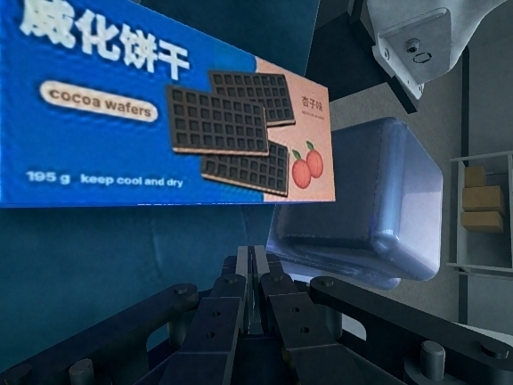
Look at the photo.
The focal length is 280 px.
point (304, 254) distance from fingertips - 0.32 metres.
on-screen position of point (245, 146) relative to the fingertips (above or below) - Above.
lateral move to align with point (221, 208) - 0.02 metres left.
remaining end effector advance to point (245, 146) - 0.04 metres.
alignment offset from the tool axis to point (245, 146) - 0.00 metres left / 0.06 metres up.
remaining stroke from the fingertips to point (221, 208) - 0.07 metres.
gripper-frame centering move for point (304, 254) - 0.09 metres right / 0.11 metres down.
